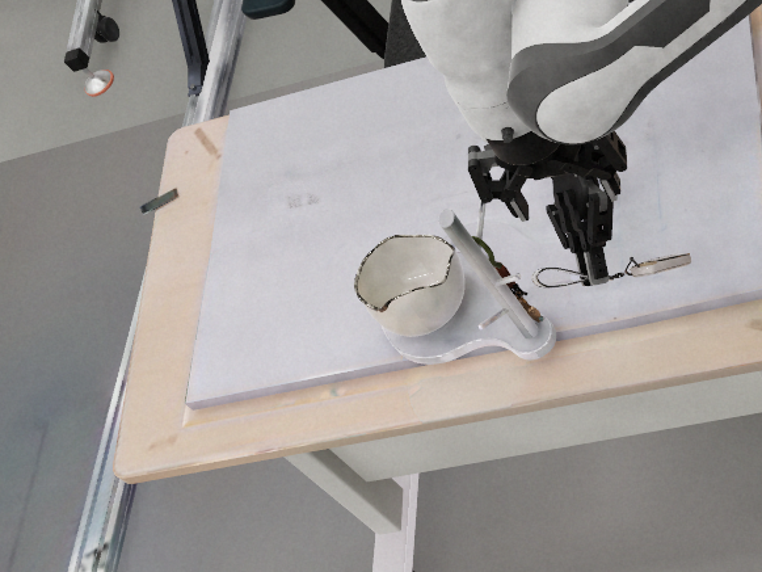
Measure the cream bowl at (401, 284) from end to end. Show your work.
Physical size ≈ 13.3 cm
Edge pixels: (375, 319), (451, 244)
Size in pixels = √((451 - 375)² + (319 - 244)²) = 107 px
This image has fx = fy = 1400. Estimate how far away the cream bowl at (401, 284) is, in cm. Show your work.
Distance from the camera = focal length · physical size / size in pixels = 1400 · 13.3 / 107 = 174.0 cm
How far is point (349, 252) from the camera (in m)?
1.879
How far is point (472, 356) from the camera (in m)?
1.748
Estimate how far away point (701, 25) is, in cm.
103.4
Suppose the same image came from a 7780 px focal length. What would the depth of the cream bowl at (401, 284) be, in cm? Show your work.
Distance from the camera = focal length · physical size / size in pixels = 7780 · 13.3 / 107 = 967.0 cm
